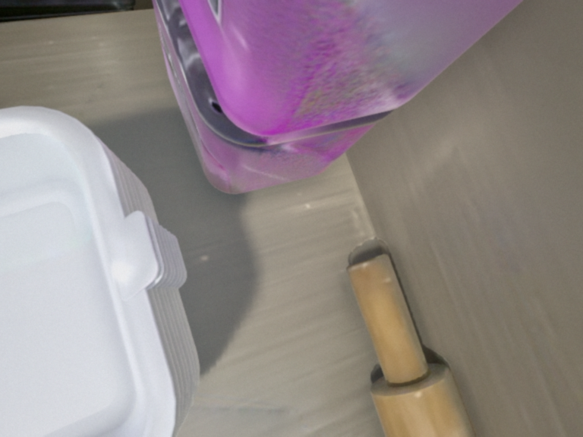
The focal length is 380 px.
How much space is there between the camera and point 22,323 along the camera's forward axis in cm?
15.8

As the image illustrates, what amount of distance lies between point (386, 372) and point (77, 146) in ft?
0.676

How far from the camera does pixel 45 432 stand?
151 mm

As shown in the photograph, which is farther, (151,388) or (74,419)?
(74,419)

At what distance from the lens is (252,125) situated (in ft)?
0.484

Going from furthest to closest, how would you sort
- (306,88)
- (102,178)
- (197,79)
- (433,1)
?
(197,79), (102,178), (306,88), (433,1)

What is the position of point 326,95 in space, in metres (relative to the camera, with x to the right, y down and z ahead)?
(0.012, -0.043, 0.132)

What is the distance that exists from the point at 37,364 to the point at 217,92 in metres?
0.132

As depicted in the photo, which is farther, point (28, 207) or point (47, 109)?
point (28, 207)

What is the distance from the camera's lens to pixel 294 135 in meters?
0.175

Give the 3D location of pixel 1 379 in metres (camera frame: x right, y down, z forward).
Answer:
(-0.116, 0.065, 0.153)

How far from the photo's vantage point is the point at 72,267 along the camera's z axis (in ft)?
0.540

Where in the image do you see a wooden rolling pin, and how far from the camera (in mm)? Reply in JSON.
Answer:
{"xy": [401, 403], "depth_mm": 216}

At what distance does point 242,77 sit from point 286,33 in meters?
0.029

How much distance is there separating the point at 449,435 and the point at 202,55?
0.229 metres

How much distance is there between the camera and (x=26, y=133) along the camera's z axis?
0.145 m

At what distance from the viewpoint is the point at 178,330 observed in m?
0.170

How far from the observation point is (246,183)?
241 mm
